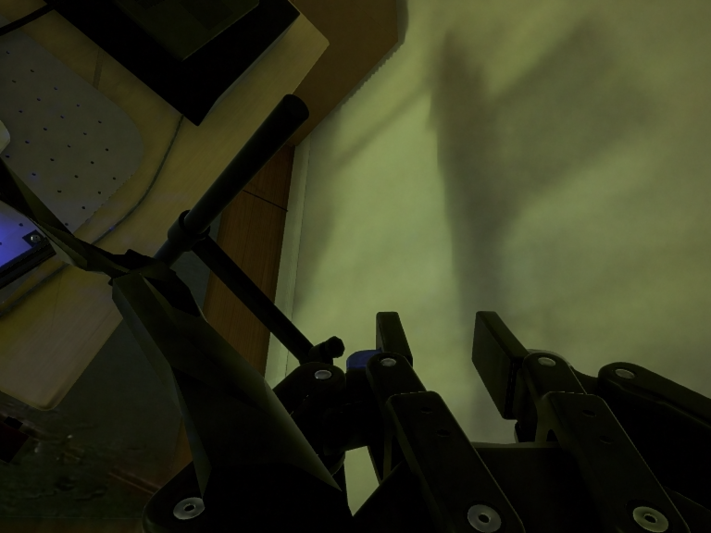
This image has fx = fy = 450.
Operator: the depth at the spot at (383, 30)? Measure in inches. Format: JSON
Robot: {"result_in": 74}
Operator: the depth at the spot at (654, 456)? Measure in inches. Format: JSON
Robot: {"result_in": 5}
Operator: the depth at the spot at (386, 356)? Measure in inches. Format: JSON
Robot: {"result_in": 5}
Operator: the depth at the spot at (188, 73)? Measure in inches. Format: JSON
Robot: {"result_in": 32}
